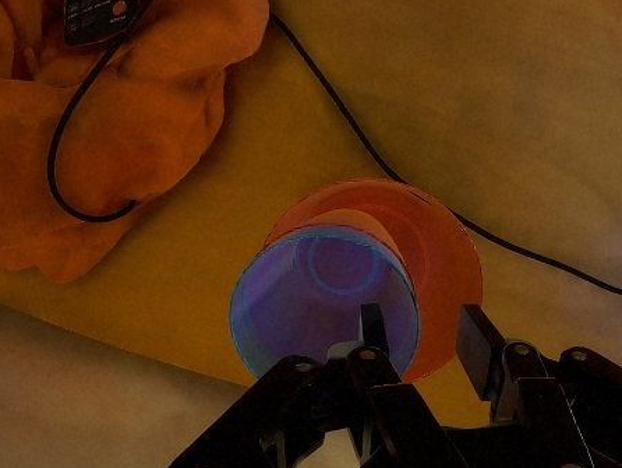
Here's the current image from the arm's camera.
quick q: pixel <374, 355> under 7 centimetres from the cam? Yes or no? no
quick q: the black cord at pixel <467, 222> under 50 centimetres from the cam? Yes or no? yes
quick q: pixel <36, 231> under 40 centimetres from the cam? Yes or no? yes
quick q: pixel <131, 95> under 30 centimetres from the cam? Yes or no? yes
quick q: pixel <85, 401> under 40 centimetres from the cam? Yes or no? yes
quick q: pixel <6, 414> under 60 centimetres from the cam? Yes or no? yes
